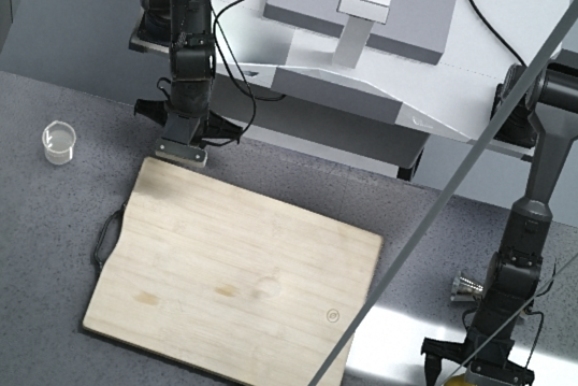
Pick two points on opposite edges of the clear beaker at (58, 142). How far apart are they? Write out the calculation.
True size: about 4.6 cm
Opposite edges: (43, 140), (73, 144)
Apparent size = sqrt((73 - 43)^2 + (144 - 140)^2) = 30 px
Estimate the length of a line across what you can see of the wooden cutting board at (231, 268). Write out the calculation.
True size: about 27.6 cm
Opposite edges: (197, 368), (258, 193)
Apparent size = sqrt((258 - 197)^2 + (368 - 193)^2) = 185 px
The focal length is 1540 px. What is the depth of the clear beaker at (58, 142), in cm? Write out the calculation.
Depth = focal length * true size / apparent size = 1540 * 4.6 / 30 = 236.1 cm
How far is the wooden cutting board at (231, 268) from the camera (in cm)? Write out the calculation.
Depth = focal length * true size / apparent size = 1540 * 27.6 / 185 = 229.8 cm
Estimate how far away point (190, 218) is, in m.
2.267
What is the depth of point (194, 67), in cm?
211.5
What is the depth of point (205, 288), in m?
2.228
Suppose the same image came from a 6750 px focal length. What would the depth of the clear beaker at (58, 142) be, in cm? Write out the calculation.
Depth = focal length * true size / apparent size = 6750 * 4.6 / 30 = 1035.0 cm
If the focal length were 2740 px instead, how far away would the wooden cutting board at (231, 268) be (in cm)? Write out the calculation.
Depth = focal length * true size / apparent size = 2740 * 27.6 / 185 = 408.8 cm
